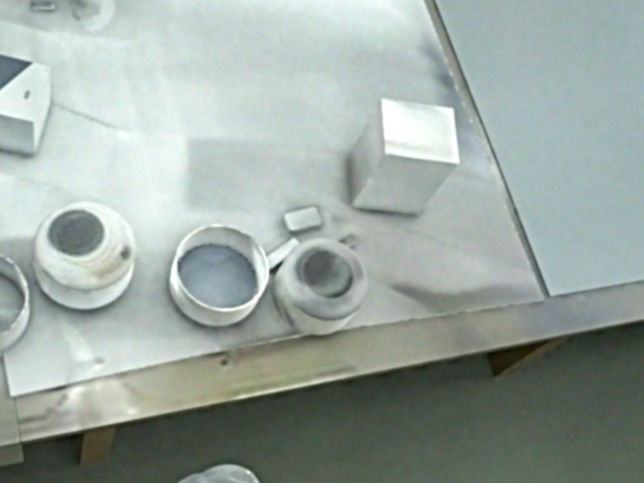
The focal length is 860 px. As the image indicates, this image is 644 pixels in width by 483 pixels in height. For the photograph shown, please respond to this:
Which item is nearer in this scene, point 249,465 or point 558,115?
point 249,465

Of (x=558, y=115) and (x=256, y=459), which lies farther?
(x=558, y=115)

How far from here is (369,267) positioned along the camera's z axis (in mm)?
1469

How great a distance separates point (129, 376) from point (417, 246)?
1.808ft

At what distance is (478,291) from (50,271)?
727 millimetres

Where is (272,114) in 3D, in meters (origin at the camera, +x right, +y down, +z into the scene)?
(-0.089, -0.229, 1.554)

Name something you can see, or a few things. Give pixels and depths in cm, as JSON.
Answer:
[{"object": "squat white cylinder", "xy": [84, 249], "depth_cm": 122.2}, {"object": "white printed carton", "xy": [4, 109], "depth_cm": 129.6}, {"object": "open white round container", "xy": [234, 281], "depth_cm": 138.4}]

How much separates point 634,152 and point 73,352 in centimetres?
118.4

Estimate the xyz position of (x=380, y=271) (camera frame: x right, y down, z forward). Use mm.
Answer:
(100, 53, 1471)

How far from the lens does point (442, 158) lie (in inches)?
54.59

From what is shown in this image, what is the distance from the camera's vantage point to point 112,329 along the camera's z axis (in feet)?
4.251

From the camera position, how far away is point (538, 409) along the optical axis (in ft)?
6.075

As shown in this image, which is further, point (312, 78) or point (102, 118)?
point (312, 78)

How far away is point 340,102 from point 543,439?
0.843 meters

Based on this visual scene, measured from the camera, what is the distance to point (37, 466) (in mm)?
1518

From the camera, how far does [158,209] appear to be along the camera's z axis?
1406 millimetres

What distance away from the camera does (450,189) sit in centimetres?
159.1

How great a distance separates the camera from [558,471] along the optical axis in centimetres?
180.0
